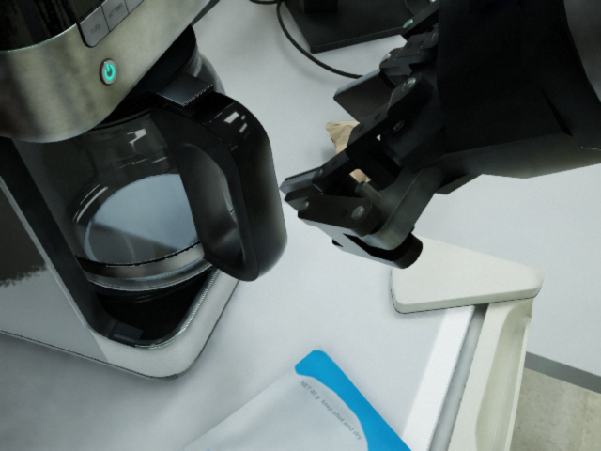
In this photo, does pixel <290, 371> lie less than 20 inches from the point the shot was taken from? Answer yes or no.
Yes
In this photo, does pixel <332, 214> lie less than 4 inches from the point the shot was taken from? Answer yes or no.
No
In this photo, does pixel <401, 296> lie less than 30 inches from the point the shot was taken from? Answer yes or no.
Yes
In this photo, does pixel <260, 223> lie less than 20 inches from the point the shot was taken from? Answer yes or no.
Yes
